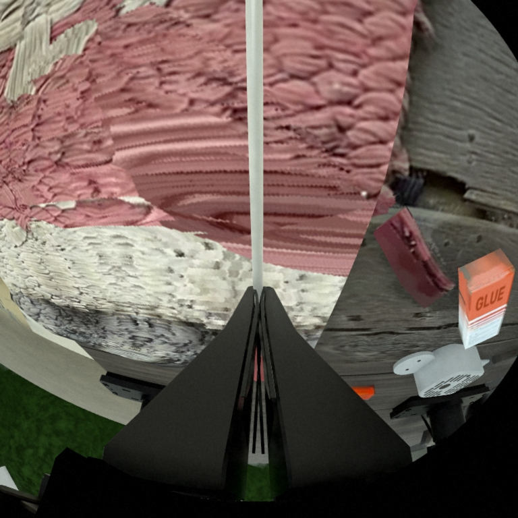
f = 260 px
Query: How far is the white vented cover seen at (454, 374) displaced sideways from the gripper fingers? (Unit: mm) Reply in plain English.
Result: The sideways correction needed to align the end effector with the white vented cover seen at (454, 374) is 190 millimetres to the right.
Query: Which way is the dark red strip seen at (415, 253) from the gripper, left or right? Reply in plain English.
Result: To bring the tool in line with the dark red strip seen at (415, 253), nudge it right.
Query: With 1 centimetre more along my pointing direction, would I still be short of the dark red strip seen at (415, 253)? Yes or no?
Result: Yes
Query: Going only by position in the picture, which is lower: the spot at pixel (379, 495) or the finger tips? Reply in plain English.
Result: The spot at pixel (379, 495) is lower in the picture.
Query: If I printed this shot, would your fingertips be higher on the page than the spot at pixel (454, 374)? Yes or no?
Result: Yes.
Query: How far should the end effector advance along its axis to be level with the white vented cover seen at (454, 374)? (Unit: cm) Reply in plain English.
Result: Along where the gripper points, the separation between its tips and the white vented cover seen at (454, 374) is 1.0 centimetres.
